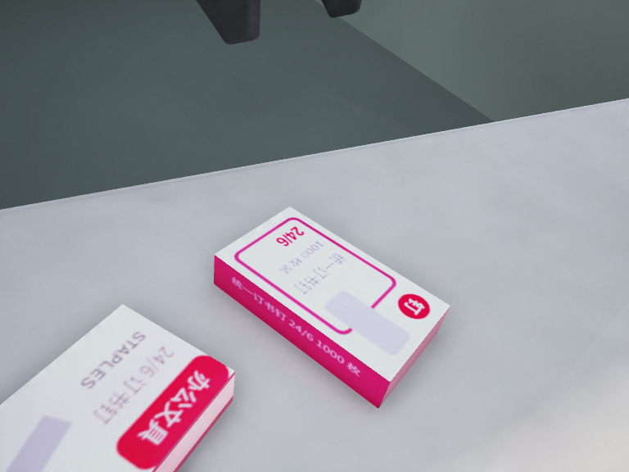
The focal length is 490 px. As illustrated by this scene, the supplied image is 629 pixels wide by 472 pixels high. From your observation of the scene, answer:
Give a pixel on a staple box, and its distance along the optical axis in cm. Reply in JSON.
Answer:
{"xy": [286, 288], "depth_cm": 15.1}

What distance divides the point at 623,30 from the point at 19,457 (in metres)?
1.93

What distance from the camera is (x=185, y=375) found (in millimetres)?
122

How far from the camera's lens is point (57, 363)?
0.12 m

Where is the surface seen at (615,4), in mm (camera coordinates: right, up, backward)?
(959, 737, -1564)

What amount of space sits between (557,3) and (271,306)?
1.98 m

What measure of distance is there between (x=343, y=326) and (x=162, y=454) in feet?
0.19

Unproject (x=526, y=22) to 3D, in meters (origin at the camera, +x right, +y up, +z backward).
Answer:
(0.794, 0.800, -1.840)

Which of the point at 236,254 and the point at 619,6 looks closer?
the point at 236,254

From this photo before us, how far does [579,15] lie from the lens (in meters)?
1.67

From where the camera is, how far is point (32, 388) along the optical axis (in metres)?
0.11

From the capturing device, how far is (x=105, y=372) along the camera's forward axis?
120 millimetres

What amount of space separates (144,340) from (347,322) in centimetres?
5.7

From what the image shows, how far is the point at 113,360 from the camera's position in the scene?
0.12 metres

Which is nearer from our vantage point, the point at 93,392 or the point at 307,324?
the point at 93,392

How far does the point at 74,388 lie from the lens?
0.12 metres

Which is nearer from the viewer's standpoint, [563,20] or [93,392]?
[93,392]

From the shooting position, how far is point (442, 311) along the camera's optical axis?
153mm
